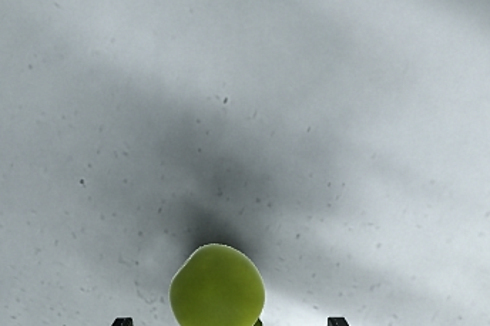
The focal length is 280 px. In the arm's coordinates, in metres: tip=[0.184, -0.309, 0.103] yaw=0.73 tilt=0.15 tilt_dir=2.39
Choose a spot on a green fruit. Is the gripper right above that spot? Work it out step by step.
Green fruit: pixel (218, 291)
Going straight down, the gripper lands at: (231, 296)
Gap right in the image ≈ -0.007 m
Gap up in the image ≈ 0.002 m
Image right, in the arm's axes = (cos(yaw), sin(yaw)) = (cos(0.73), sin(0.73)) = (0.745, 0.667)
Image up, in the arm's axes = (-sin(yaw), cos(yaw)) = (-0.667, 0.745)
Move = gap right × image right + gap up × image up = -0.007 × (0.745, 0.667) + 0.002 × (-0.667, 0.745) = (-0.007, -0.003) m
New position = tip + move = (0.184, -0.309) + (-0.007, -0.003) = (0.177, -0.312) m
Length of the move = √((-0.007)² + (-0.003)²) = 0.008 m
Lined up (within 0.02 m)? 0.008 < 0.02, so yes
